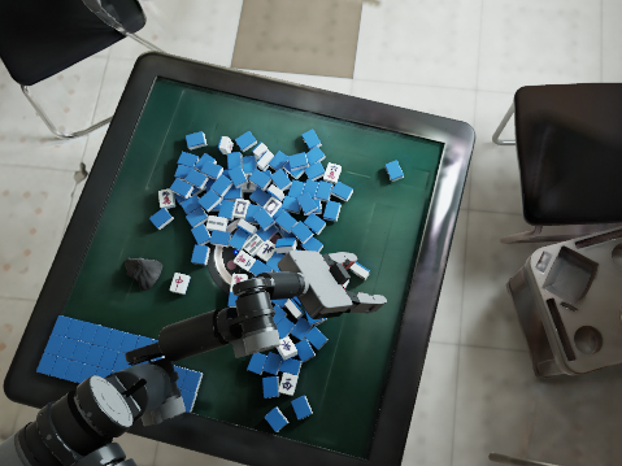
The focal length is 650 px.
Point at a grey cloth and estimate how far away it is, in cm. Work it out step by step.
Pixel: (147, 277)
Endpoints: (127, 274), (159, 274)
Size in the image = 159 - 127 = 32 px
True size ≈ 7.7 cm
Depth = focal length * true size / size in the image = 650 * 7.7 / 32 = 156.4 cm
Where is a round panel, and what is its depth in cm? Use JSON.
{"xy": [223, 256], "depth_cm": 164.0}
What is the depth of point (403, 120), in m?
1.741
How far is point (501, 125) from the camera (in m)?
2.422
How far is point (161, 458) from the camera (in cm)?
221.9
